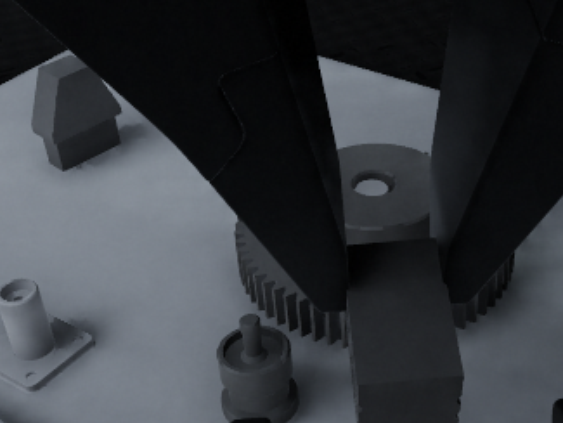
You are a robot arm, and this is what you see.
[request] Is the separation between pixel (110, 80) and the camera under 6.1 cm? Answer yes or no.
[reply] No
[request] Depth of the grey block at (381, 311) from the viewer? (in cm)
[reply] 11.7
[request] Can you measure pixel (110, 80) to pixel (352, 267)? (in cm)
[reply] 4.9
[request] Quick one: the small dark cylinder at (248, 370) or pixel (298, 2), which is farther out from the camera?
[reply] small dark cylinder at (248, 370)
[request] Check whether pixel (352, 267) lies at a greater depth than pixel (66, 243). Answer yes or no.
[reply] No
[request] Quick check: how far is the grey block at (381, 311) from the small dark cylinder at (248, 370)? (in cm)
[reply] 6.4
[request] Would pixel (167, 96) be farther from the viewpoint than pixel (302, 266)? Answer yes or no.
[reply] No
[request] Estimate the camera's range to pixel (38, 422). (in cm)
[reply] 19.1
